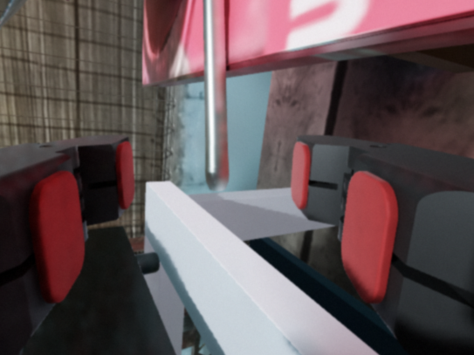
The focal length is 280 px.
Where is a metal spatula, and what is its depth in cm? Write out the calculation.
Position in the image: (216, 82)
Endpoints: (203, 44), (225, 43)
Size in pixels = sqrt((225 - 203)**2 + (44 - 43)**2) = 22 px
Actual size ~ 1.2 cm
Distance = focal length * actual size / size in pixels = 280 * 1.2 / 22 = 15.3 cm
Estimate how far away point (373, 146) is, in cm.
11.3
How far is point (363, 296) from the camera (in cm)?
7.7
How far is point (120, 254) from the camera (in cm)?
27.9
